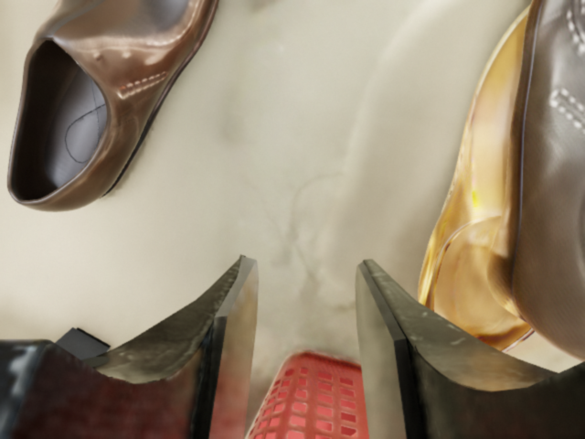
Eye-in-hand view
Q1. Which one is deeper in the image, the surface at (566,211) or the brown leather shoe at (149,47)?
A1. the brown leather shoe at (149,47)

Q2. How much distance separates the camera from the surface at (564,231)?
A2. approximately 26.8 cm

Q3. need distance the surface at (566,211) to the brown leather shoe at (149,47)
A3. approximately 27.4 cm

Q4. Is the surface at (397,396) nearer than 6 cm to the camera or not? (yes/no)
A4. no

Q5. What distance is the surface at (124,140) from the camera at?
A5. approximately 37.2 cm

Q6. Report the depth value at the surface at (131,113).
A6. approximately 35.9 cm

